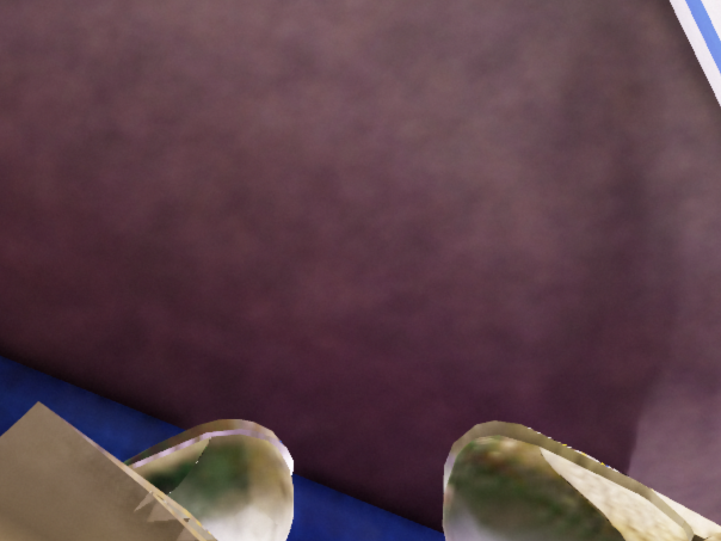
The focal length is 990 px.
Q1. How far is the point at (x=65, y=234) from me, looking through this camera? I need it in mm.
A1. Roughly 308 mm

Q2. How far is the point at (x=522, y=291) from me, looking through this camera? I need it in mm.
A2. Roughly 309 mm

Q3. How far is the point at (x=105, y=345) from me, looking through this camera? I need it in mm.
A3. Roughly 323 mm

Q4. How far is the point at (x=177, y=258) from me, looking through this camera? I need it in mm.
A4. Roughly 310 mm

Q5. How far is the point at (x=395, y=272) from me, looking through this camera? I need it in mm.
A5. Roughly 309 mm

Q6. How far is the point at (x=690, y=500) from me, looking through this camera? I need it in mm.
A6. Roughly 337 mm

